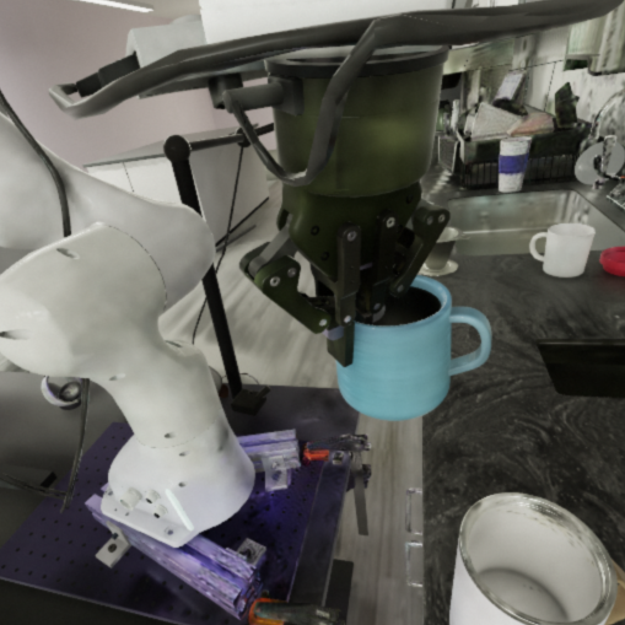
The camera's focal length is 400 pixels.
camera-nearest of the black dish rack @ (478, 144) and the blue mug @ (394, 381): the blue mug
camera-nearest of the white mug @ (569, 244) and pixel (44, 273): pixel (44, 273)
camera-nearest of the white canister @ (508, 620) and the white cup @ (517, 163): the white canister
